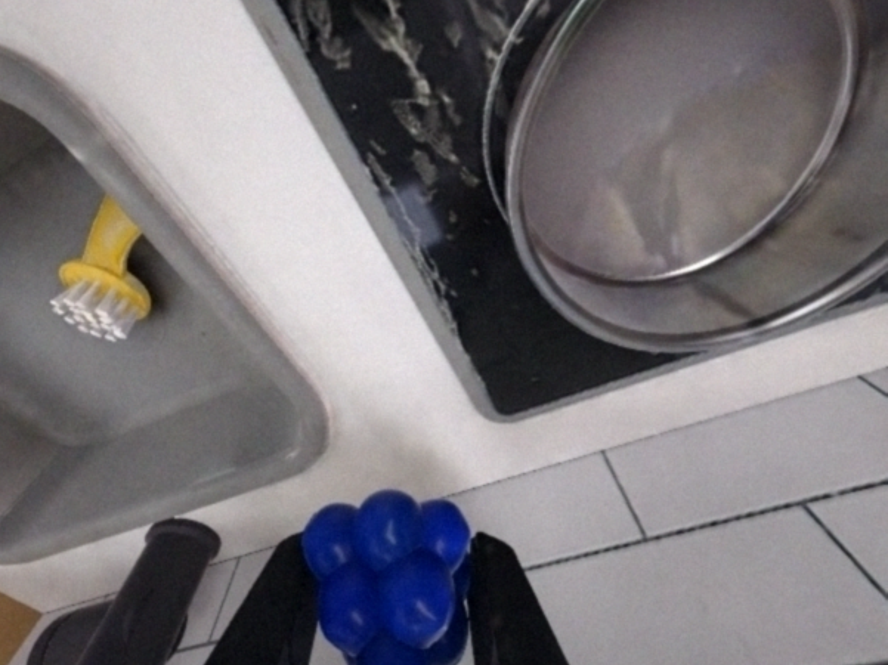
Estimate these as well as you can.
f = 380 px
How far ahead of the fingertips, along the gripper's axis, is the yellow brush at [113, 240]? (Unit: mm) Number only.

89

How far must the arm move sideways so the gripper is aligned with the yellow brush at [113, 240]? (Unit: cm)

left: 13.4

